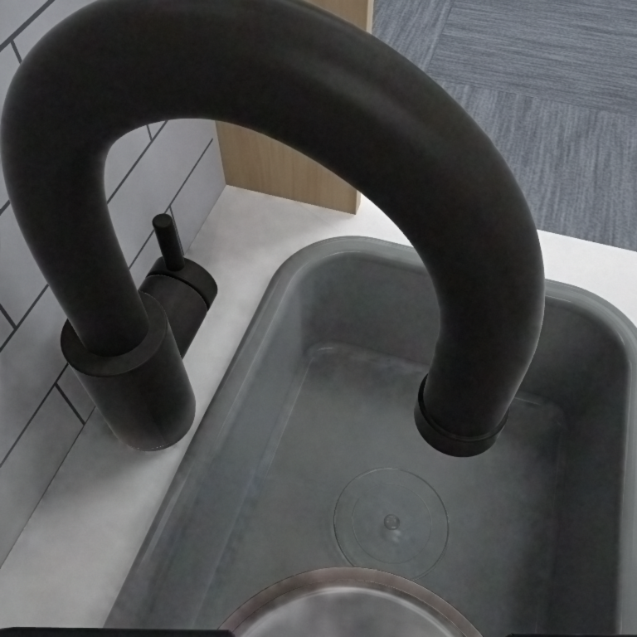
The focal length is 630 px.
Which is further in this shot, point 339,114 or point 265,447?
point 265,447

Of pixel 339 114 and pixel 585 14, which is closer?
pixel 339 114

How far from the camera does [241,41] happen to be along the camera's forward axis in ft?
0.33

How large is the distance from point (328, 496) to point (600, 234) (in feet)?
3.43

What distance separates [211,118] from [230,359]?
0.602 feet

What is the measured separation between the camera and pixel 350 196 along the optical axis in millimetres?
330

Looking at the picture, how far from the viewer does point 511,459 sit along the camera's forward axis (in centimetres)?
32.8

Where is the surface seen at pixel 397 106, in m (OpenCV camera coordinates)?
(0.013, -0.035, 0.104)

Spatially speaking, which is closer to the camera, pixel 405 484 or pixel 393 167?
pixel 393 167

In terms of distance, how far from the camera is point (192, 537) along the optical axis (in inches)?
9.94

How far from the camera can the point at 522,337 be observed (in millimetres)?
138

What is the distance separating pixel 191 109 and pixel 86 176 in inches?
1.84

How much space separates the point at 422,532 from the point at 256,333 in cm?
12.6

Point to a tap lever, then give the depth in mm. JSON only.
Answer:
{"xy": [179, 270], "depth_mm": 252}

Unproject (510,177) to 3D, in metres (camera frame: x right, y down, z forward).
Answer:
(0.036, -0.026, 0.117)

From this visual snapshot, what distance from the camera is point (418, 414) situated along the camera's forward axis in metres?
0.18

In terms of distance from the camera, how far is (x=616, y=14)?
5.292 ft

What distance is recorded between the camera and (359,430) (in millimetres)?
338
